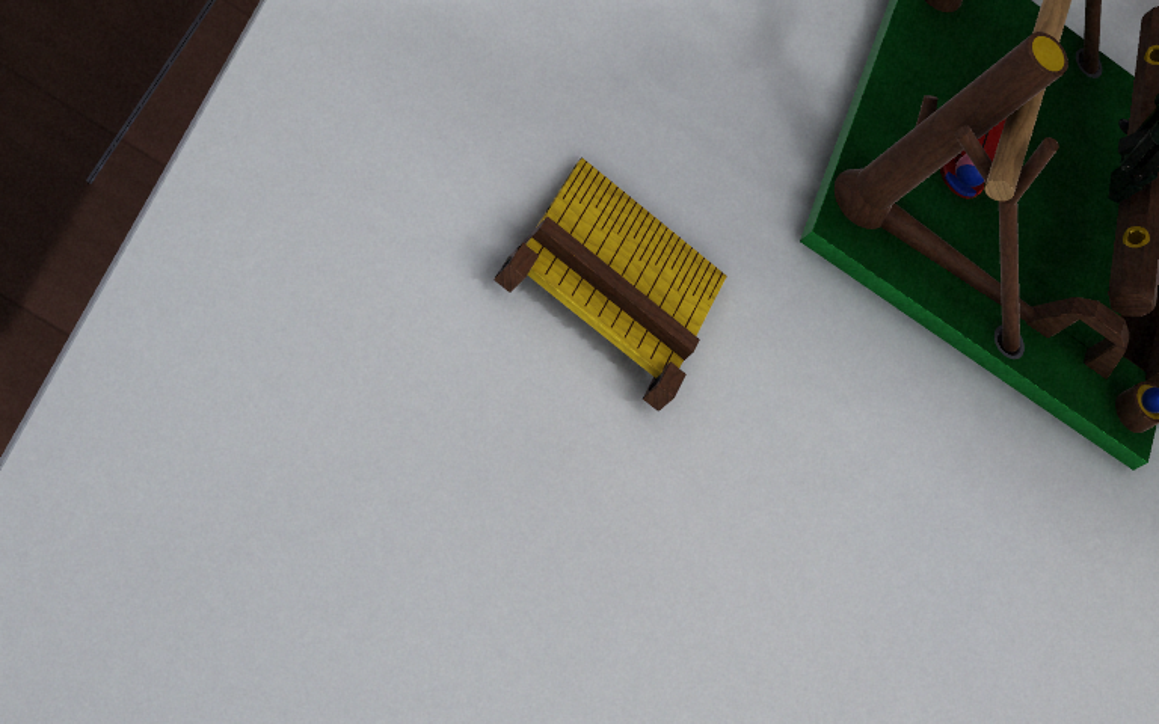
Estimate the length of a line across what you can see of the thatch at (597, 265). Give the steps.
Physical size ≈ 9.6 cm
Opposite edges: (540, 220), (696, 345)
Size in pixels = √((696 − 540)² + (345 − 220)²) = 200 px
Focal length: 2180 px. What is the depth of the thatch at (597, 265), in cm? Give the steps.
Depth = focal length × physical size / size in pixels = 2180 × 9.6 / 200 = 104.6 cm
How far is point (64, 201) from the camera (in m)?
1.780
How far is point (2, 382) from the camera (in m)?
1.690
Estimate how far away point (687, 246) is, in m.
1.082
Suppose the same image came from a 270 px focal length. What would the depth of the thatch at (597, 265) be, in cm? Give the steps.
Depth = focal length × physical size / size in pixels = 270 × 9.6 / 200 = 13.0 cm
